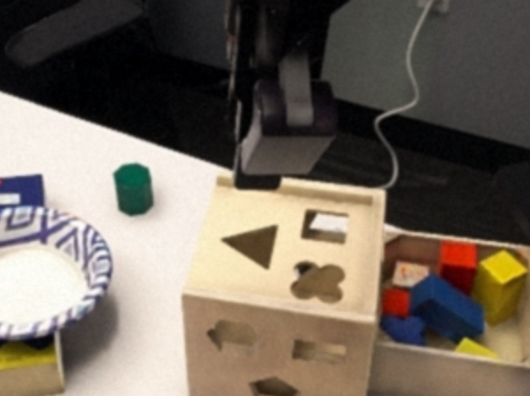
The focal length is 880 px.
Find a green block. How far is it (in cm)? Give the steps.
Location: (138, 194)
Endpoints: (130, 164), (137, 214)
Span in pixels = sqrt((137 - 130)**2 + (214 - 164)**2) = 50 px
Physical span ~ 5.2 cm
Distance = focal length * physical span / span in pixels = 880 * 5.2 / 50 = 91.5 cm
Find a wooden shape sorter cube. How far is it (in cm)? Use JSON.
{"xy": [242, 326], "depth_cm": 77.3}
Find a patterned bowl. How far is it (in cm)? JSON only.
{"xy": [43, 257], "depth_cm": 81.0}
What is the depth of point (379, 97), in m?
2.107
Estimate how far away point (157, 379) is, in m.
0.752
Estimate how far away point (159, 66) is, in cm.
240.6
